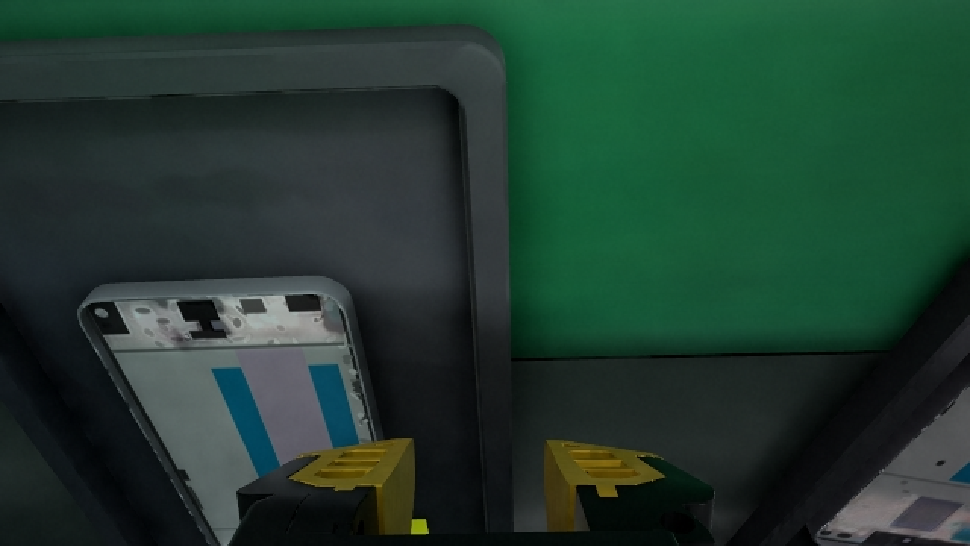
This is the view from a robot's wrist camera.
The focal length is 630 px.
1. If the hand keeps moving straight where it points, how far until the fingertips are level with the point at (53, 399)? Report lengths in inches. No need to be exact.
about 1 inch
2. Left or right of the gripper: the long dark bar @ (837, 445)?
right
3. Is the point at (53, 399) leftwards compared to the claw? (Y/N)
Y
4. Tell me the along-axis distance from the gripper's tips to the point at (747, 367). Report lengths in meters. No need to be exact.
about 0.03 meters
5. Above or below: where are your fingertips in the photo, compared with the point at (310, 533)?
above
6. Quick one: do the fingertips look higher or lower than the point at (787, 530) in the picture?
higher
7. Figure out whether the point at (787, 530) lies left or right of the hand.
right
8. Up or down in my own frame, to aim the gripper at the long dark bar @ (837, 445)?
down
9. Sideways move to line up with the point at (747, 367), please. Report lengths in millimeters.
87 millimeters right
